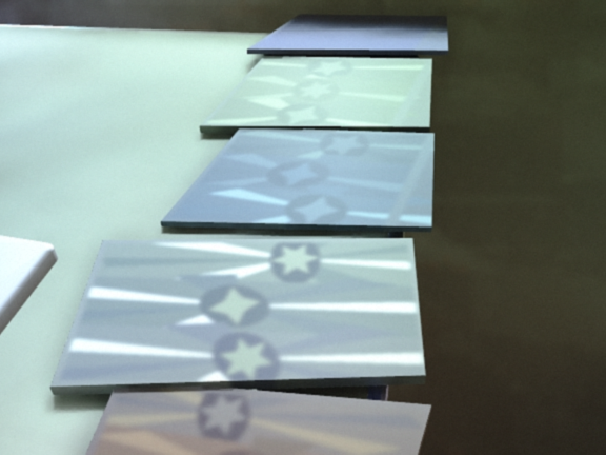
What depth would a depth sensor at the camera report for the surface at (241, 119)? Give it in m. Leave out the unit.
0.348
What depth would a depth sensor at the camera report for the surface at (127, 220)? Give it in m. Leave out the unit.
0.301
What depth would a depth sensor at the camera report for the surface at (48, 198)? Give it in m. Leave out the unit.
0.316
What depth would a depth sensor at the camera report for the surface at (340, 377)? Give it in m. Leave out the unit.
0.226
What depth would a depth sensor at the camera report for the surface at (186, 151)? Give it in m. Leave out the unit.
0.339
